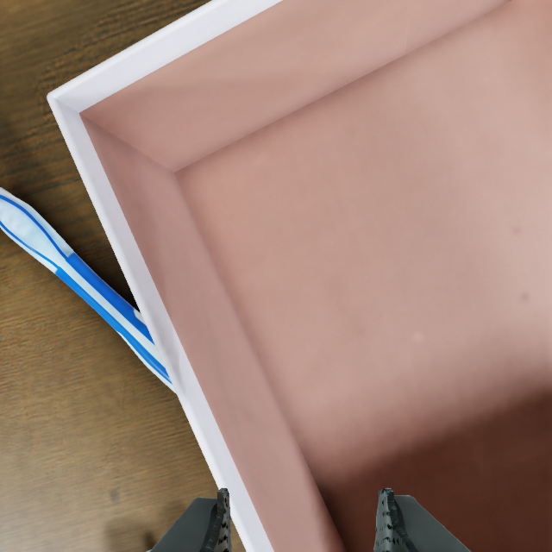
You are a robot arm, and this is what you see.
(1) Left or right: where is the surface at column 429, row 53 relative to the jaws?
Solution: right
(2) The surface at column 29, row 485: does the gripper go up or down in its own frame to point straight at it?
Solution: down
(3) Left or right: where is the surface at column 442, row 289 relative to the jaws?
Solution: right
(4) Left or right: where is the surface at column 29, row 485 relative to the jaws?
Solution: left
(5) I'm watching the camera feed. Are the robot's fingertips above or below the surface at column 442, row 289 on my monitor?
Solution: Below.
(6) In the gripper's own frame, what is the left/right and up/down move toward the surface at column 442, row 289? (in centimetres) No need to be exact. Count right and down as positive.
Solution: [5, 2]
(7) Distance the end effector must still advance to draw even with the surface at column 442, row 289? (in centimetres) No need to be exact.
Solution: 13
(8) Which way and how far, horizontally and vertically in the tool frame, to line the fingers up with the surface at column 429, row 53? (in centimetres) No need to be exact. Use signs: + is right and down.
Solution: [5, -6]
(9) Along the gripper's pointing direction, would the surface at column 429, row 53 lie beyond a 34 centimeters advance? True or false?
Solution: False.
